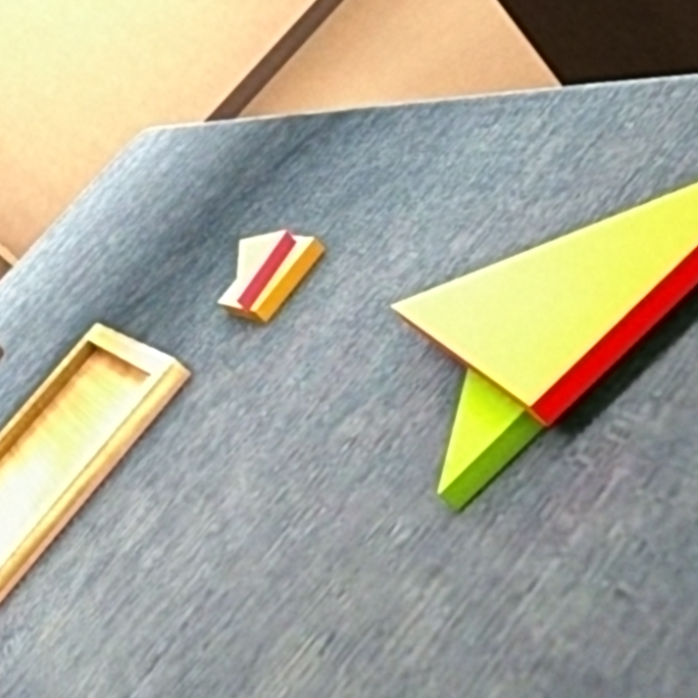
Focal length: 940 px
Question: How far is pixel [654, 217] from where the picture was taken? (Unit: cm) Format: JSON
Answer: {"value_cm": 19}

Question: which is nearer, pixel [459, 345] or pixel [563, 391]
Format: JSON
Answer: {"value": "pixel [563, 391]"}

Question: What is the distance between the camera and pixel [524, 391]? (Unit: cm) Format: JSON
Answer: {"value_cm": 18}

